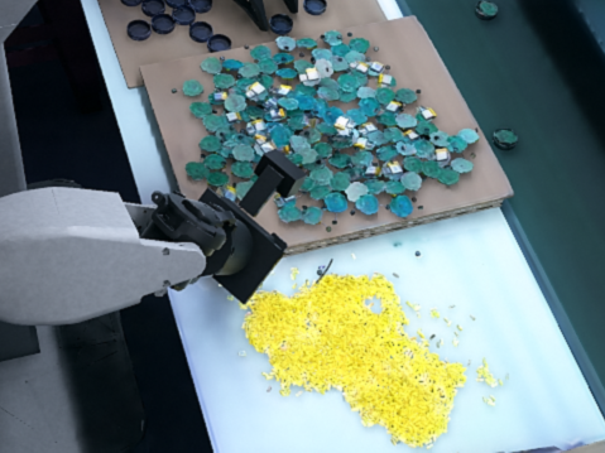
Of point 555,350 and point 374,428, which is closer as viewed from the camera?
point 374,428

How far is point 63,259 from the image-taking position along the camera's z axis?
91.1 centimetres

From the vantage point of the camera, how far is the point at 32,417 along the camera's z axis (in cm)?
159.8

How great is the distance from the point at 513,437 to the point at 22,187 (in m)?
0.61

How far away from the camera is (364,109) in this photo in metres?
1.33

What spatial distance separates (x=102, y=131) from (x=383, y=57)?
0.97 meters

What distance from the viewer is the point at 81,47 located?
2.11 meters

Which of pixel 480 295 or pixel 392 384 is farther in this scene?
pixel 480 295

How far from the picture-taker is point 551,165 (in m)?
1.36

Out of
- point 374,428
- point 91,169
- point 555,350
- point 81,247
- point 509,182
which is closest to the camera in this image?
point 81,247

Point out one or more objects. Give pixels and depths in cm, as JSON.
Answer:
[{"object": "circuit board", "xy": [375, 138], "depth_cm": 130.4}, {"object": "cardboard sheet", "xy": [418, 52], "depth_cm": 140.2}, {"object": "white board", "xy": [513, 319], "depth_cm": 122.1}]

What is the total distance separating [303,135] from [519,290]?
299 millimetres

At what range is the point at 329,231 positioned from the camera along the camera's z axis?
122.5 cm

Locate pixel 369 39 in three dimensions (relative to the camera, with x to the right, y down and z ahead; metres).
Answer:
(0.083, -0.232, 1.406)

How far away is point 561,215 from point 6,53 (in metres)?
1.17

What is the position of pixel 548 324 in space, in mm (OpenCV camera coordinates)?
(266, 106, 1222)

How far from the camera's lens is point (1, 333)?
1586 millimetres

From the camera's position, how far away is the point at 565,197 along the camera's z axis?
1.34m
